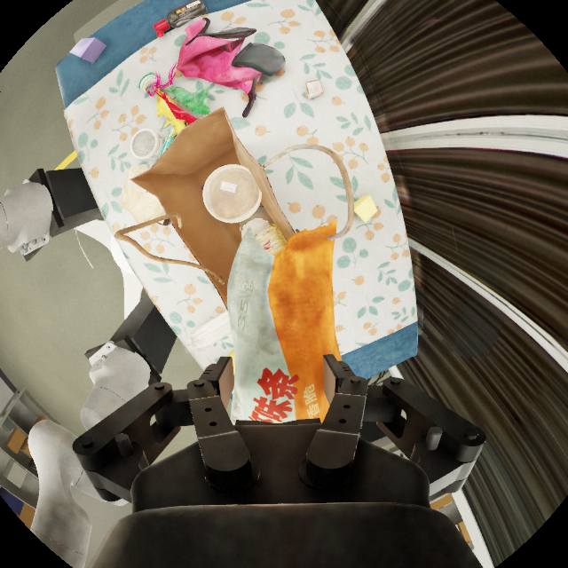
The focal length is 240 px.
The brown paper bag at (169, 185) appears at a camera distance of 27.3 cm.
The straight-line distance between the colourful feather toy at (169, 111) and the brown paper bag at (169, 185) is 19.1 cm.
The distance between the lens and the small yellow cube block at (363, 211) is 43.3 cm.
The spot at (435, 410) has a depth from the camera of 7.1 cm.
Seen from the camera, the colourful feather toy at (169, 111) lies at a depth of 32.1 cm.
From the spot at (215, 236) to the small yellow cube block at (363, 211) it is 27.5 cm.
